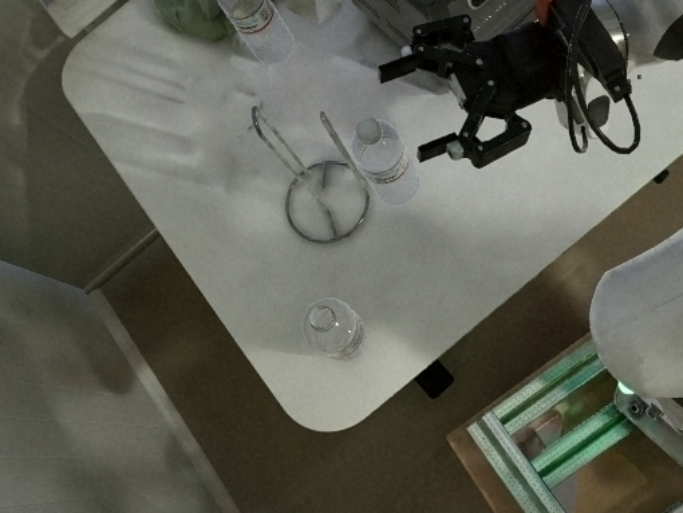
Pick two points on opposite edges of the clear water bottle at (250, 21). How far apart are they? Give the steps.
True size ≈ 6.3 cm
Edges: (237, 31), (274, 6)
Size in the image = √((274 − 237)² + (31 − 6)²) = 45 px
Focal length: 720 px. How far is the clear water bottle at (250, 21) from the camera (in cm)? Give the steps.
Distance = focal length × true size ÷ size in the image = 720 × 6.3 ÷ 45 = 100.8 cm
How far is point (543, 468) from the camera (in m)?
0.83
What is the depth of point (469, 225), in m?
0.97
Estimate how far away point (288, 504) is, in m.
1.66
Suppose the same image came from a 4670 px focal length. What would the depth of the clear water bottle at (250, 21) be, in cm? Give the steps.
Distance = focal length × true size ÷ size in the image = 4670 × 6.3 ÷ 45 = 653.8 cm
